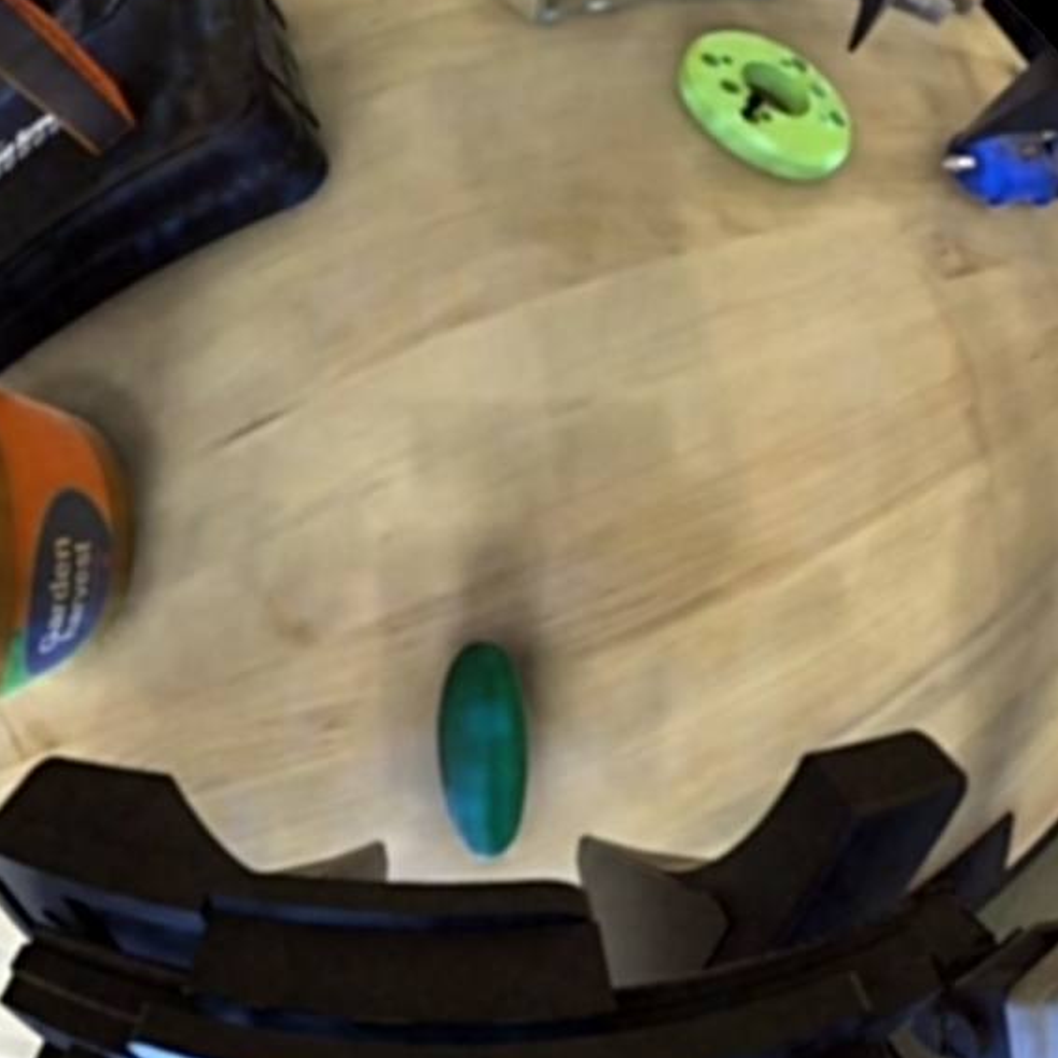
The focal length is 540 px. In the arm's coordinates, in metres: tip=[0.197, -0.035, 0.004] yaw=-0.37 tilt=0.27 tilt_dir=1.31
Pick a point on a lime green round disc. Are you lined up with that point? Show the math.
Lime green round disc: at (812, 125)
Spot straight below the gripper: (482, 797)
Error right in the image ≈ 0.162 m
Error up in the image ≈ 0.282 m
Image right, in the arm's axes = (cos(yaw), sin(yaw)) = (cos(-0.37), sin(-0.37)) = (0.932, -0.362)
Image up, in the arm's axes = (-sin(yaw), cos(yaw)) = (0.362, 0.932)
Move = error right × image right + error up × image up = 0.162 × (0.932, -0.362) + 0.282 × (0.362, 0.932) = (0.253, 0.204) m
Goal = tip + move = (0.197, -0.035) + (0.253, 0.204) = (0.450, 0.169) m
Length of the move = √(0.253² + 0.204²) = 0.325 m
Lined up (within 0.02 m)? 0.325 ≥ 0.02, so no
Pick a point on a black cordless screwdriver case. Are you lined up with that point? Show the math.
Black cordless screwdriver case: at (178, 51)
Spot straight below the gripper: (482, 797)
Error right in the image ≈ -0.109 m
Error up in the image ≈ 0.287 m
Image right, in the arm's axes = (cos(yaw), sin(yaw)) = (cos(-0.37), sin(-0.37)) = (0.932, -0.362)
Image up, in the arm's axes = (-sin(yaw), cos(yaw)) = (0.362, 0.932)
Move = error right × image right + error up × image up = -0.109 × (0.932, -0.362) + 0.287 × (0.362, 0.932) = (0.002, 0.307) m
Goal = tip + move = (0.197, -0.035) + (0.002, 0.307) = (0.199, 0.272) m
Length of the move = √(0.002² + 0.307²) = 0.307 m
Lined up (within 0.02 m)? 0.307 ≥ 0.02, so no
